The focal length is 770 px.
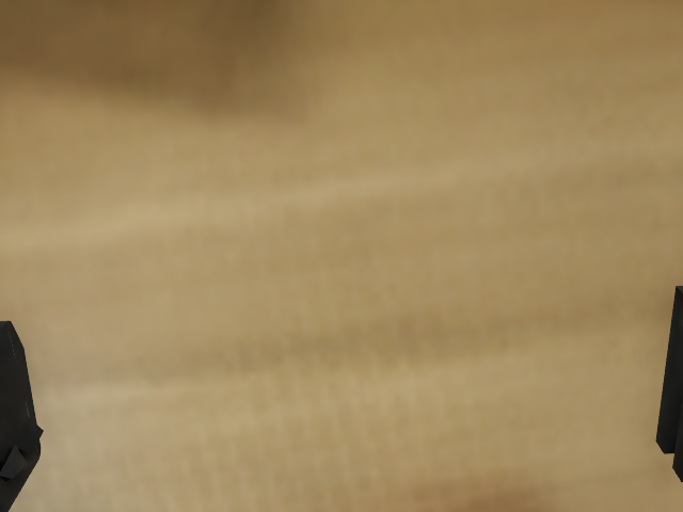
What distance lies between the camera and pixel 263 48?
95 millimetres

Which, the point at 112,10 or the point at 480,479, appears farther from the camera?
the point at 480,479

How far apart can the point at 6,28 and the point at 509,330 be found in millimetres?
75

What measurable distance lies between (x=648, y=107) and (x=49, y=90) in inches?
2.95

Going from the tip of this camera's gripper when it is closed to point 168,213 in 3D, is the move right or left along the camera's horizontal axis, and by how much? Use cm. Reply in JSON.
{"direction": "left", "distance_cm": 2.4}

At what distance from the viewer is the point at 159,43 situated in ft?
0.309

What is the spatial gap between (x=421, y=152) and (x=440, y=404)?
3.7 cm

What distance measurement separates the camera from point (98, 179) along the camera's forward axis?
0.099 meters

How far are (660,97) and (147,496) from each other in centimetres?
9.0

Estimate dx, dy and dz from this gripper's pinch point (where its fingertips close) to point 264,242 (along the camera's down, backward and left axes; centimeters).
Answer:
(-1.3, -3.2, 1.1)

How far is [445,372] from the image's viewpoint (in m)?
0.109

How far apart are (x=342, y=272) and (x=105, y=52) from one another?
0.134 feet

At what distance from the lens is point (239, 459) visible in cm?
11.3

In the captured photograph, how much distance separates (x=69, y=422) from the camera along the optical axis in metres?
0.110

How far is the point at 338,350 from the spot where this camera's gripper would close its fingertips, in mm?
37

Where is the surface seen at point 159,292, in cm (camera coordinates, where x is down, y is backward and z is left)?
(0.5, -10.4, 2.5)

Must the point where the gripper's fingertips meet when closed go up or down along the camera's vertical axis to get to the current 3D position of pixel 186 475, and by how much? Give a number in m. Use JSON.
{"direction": "down", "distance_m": 0.021}

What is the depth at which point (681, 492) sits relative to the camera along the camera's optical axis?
116mm

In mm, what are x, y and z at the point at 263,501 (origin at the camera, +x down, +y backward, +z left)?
(37, -115, 12)

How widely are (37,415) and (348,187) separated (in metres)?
0.055

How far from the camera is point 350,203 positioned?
101 millimetres

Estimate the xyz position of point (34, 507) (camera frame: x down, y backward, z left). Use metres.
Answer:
(0.037, -0.115, 0.045)

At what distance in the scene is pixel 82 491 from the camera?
0.374 ft
